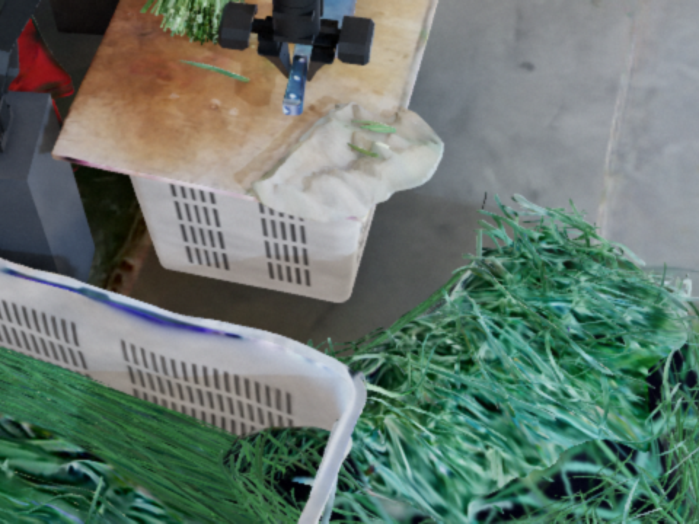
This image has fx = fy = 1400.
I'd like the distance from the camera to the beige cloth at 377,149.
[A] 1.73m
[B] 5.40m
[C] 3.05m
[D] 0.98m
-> A
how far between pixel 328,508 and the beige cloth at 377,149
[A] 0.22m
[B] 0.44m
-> B
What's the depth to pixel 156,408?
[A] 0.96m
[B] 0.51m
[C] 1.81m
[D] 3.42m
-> C
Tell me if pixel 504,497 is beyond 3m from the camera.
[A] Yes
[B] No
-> B
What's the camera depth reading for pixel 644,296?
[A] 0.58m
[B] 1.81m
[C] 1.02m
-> B
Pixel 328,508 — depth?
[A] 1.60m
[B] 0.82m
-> A
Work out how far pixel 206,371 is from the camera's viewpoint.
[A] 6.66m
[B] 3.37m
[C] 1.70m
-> C
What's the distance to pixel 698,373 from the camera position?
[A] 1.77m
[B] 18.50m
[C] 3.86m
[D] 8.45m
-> A
